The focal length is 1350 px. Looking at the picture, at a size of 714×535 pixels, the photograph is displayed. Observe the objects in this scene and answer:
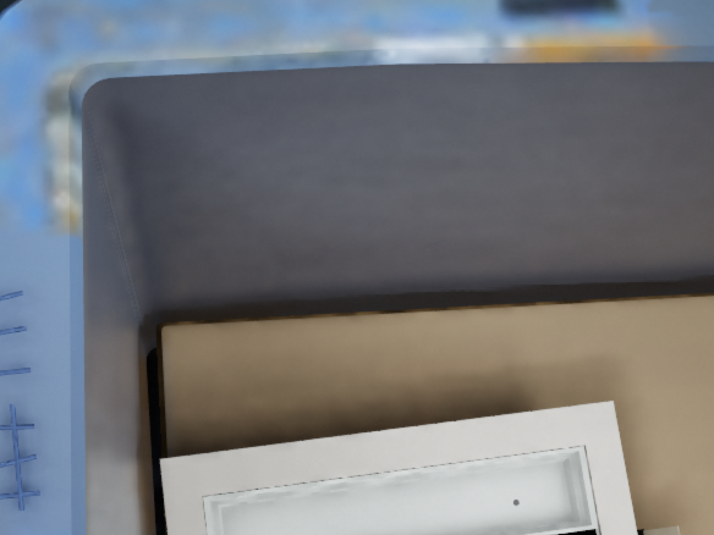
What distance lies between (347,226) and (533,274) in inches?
4.51

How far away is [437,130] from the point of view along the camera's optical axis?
1.052ft

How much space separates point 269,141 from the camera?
31.8 cm

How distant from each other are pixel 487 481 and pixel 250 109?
0.667 feet

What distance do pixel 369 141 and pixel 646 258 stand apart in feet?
0.610

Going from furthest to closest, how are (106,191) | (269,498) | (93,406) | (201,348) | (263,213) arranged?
(201,348), (269,498), (263,213), (106,191), (93,406)

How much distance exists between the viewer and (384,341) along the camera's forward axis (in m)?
0.489

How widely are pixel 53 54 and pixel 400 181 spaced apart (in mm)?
121

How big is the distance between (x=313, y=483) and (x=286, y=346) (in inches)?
2.50

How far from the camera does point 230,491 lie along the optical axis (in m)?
0.434

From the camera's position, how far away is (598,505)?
17.55 inches

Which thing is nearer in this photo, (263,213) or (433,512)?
(263,213)

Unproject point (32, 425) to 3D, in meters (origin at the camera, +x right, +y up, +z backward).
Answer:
(-0.060, -0.029, -0.247)

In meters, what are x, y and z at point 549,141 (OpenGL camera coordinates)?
(0.048, 0.031, -0.334)

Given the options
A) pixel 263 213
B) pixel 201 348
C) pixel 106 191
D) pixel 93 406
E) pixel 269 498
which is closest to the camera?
pixel 93 406

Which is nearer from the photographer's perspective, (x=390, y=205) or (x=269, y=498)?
(x=390, y=205)

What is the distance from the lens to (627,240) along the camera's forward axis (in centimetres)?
44.9

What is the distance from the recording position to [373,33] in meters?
0.273

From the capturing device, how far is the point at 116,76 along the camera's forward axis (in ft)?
0.882

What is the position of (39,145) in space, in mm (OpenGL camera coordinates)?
(-62, 24, -262)

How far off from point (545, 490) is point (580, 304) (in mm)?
79

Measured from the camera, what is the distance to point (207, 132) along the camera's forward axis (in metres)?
0.308

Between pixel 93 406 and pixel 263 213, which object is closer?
pixel 93 406
